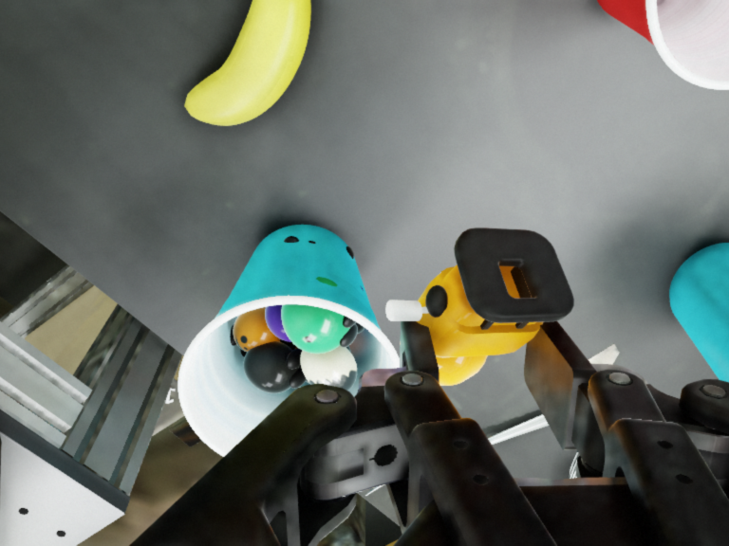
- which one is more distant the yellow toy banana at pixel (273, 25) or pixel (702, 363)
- Pixel (702, 363).
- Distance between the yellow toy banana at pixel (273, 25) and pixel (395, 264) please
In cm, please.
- 15.3 cm.
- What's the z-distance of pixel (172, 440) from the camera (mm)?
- 1374 mm.
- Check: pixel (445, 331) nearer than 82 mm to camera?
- No.
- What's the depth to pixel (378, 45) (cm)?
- 29.1 cm.
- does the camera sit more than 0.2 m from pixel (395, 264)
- Yes.
